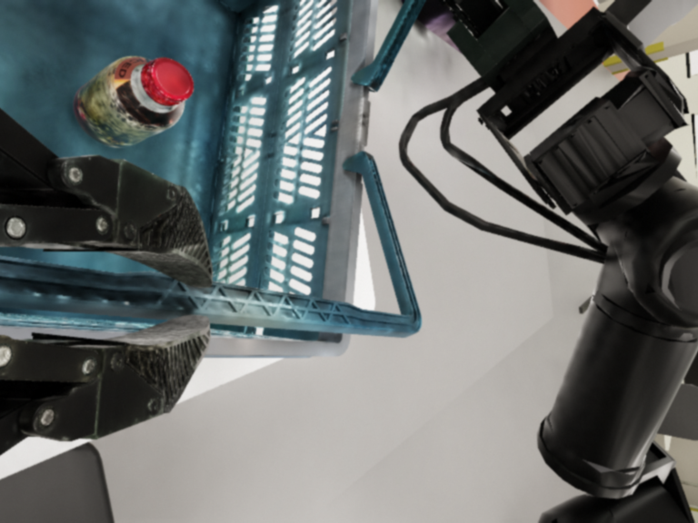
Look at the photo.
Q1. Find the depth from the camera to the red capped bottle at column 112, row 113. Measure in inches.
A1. 16.4

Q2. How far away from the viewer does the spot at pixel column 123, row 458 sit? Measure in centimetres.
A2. 122.3

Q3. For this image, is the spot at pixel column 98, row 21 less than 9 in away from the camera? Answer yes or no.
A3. no

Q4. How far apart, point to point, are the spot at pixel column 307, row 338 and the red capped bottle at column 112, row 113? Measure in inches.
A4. 10.3

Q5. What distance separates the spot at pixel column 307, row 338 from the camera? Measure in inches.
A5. 16.4

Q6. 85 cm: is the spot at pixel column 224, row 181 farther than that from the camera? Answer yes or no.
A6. no

